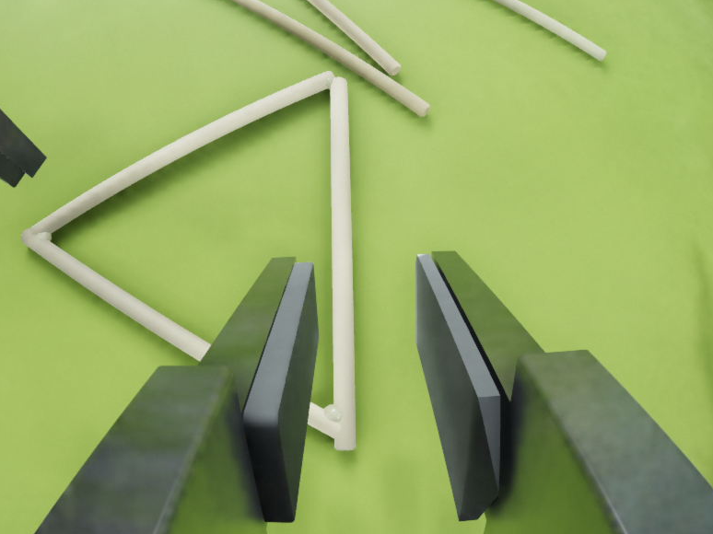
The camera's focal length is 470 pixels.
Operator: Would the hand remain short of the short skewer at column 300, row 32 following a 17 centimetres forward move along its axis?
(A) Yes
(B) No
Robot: B
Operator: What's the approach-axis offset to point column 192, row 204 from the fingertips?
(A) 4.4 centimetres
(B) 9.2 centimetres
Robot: A
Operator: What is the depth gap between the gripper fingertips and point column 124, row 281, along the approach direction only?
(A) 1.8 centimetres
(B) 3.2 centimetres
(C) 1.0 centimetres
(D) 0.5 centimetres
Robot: B
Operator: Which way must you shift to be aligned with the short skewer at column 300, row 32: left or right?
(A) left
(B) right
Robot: A
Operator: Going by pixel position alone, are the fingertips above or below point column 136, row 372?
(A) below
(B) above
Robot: B
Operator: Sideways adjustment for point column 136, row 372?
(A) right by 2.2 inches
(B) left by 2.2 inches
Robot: B
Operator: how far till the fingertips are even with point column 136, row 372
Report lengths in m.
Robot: 0.018 metres.
